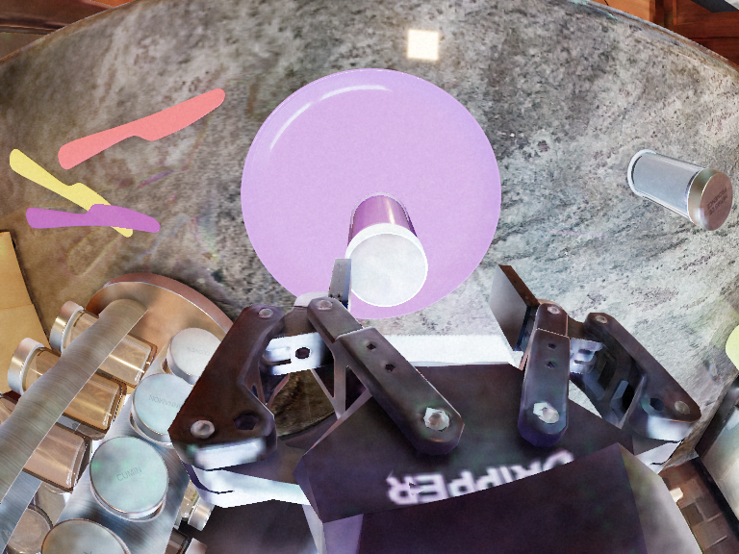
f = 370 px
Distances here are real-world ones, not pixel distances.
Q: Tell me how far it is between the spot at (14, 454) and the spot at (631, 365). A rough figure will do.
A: Roughly 0.29 metres.
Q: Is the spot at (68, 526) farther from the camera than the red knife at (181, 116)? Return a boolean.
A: False
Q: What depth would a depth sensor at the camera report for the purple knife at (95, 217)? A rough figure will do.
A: Roughly 0.26 metres.
